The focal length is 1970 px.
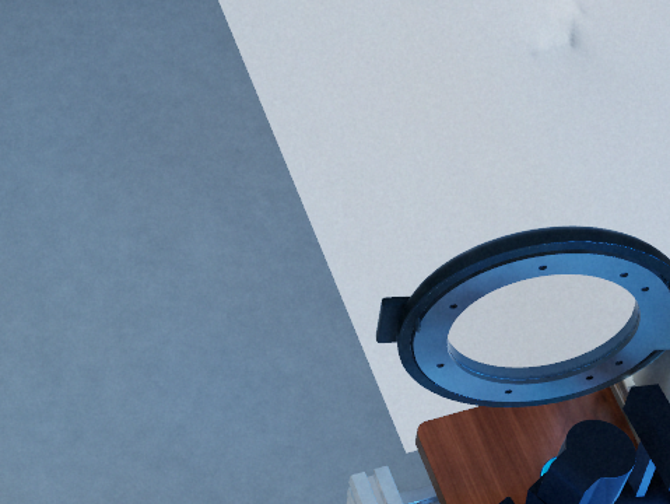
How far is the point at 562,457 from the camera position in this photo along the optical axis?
1504 mm

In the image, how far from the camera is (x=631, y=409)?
1570 mm

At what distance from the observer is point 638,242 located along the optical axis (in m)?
1.621

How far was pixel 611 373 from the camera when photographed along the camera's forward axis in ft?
5.784

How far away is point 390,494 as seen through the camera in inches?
70.75

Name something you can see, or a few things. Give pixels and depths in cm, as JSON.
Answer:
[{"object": "round washing machine door", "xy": [535, 326], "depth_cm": 170.0}]

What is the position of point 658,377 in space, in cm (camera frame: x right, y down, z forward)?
(30.0, 11.6, 182.0)

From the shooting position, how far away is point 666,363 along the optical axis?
1795mm

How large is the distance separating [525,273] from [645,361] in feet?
0.659

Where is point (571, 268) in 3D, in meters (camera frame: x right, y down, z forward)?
(0.195, 0.013, 1.621)

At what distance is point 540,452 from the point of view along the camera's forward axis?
1879 millimetres

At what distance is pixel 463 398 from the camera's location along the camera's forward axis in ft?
5.819
